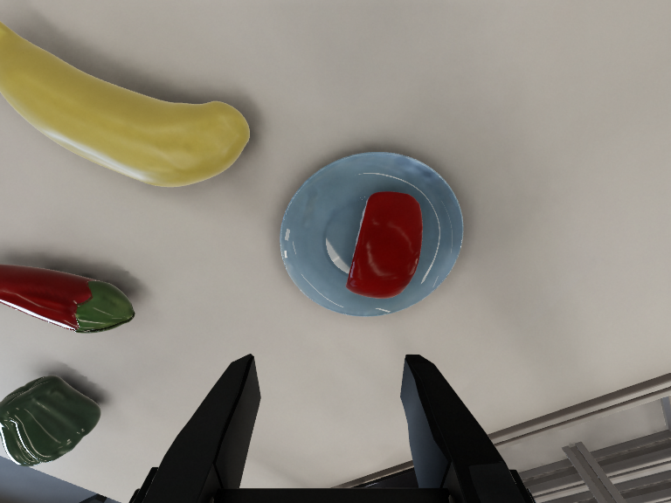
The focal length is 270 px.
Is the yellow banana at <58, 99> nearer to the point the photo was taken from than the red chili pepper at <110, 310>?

Yes

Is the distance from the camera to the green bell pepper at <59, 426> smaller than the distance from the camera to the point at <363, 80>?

No

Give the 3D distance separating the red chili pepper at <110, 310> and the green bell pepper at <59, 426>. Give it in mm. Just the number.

116

